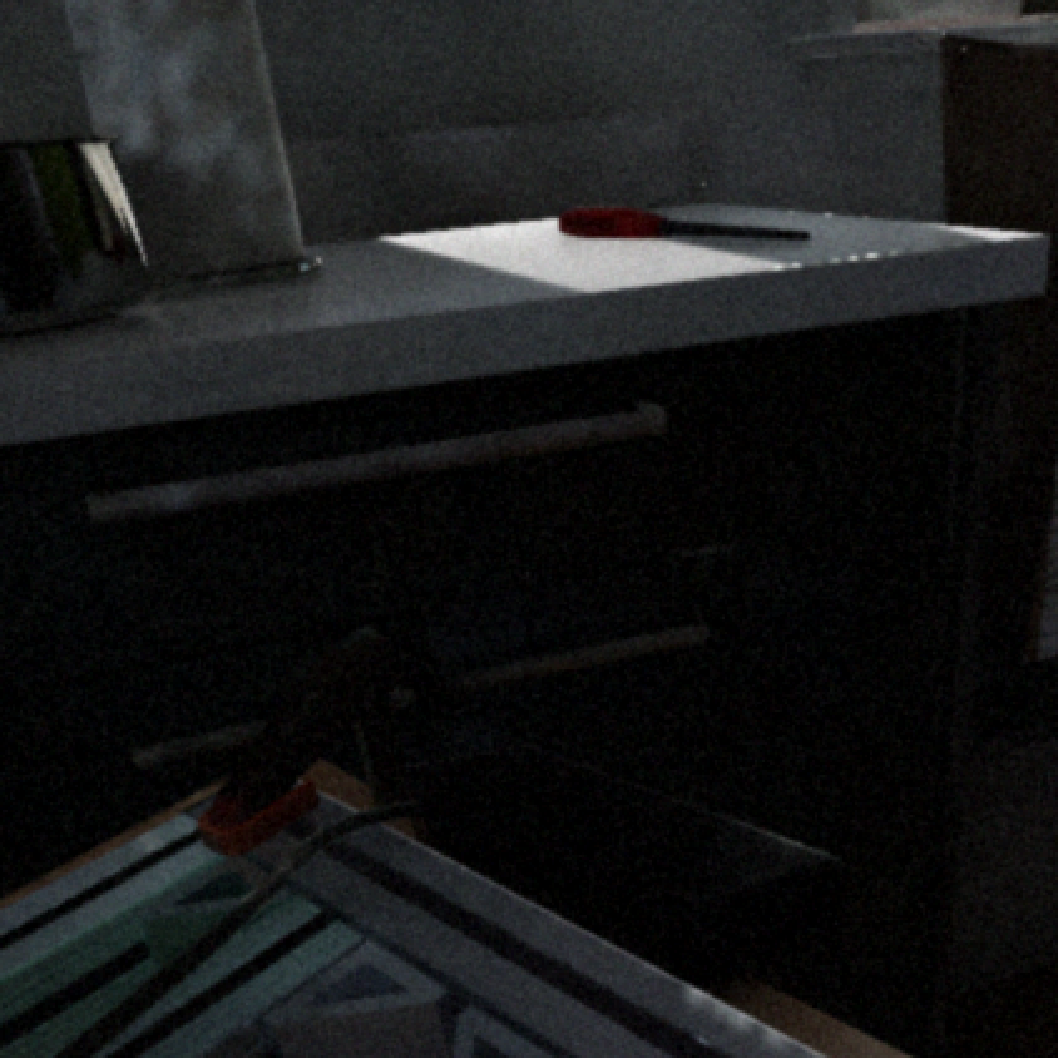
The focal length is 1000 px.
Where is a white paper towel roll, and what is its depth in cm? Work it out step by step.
Position in the image: (156, 33)
Opposite edges: (78, 58), (257, 21)
Size in pixels = √((257 - 78)² + (58 - 21)²) = 183 px
Physical size ≈ 12.7 cm
Distance = focal length · physical size / size in pixels = 1000 · 12.7 / 183 = 69.4 cm
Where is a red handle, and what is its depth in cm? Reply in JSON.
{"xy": [572, 221], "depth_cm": 89.8}
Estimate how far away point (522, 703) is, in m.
0.715
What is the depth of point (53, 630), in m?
0.594
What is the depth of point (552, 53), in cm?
111.4
